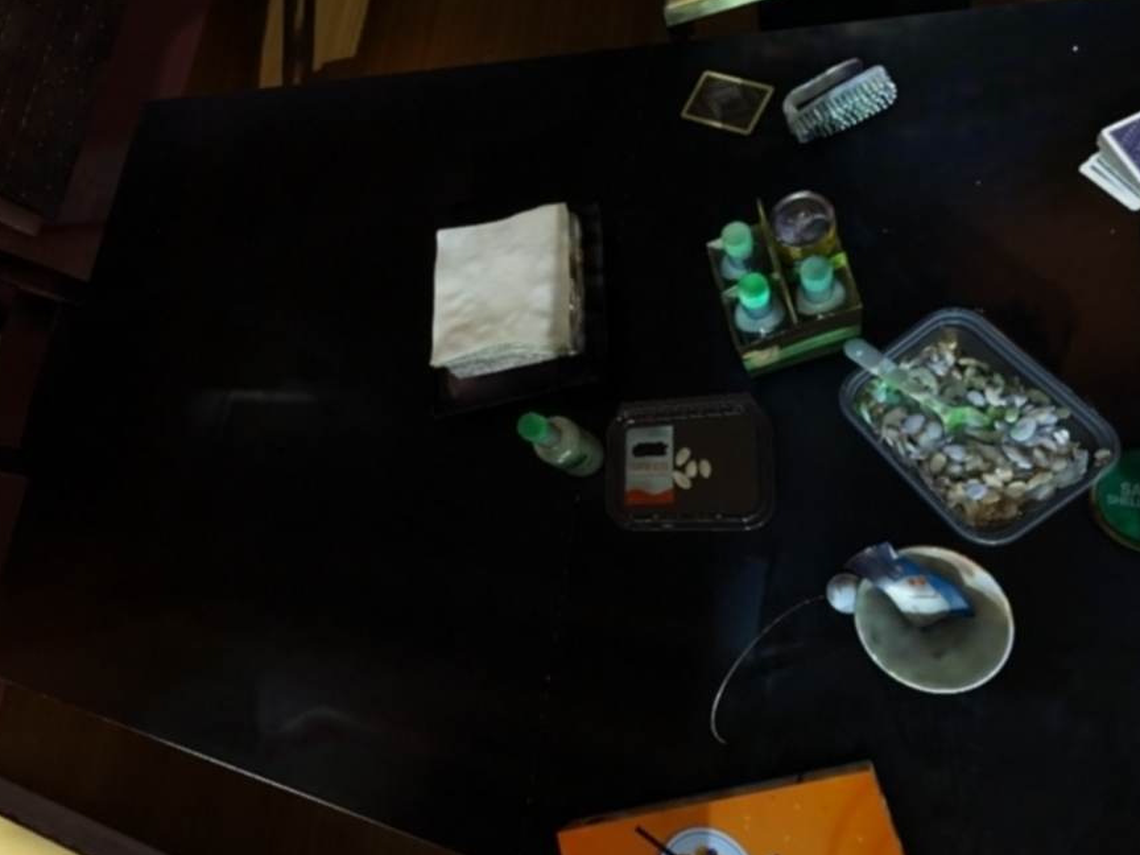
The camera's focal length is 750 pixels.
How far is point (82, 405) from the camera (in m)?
1.184
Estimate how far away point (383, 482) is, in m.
0.932
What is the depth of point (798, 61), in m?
0.853
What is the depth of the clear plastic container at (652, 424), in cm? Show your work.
Actual size ≈ 17.4 cm
Opposite edges: (605, 461), (774, 461)
Apparent size = 774 - 605 = 169 px
Distance from the camera = focal length · actual size / apparent size = 750 · 17.4 / 169 = 77.2 cm
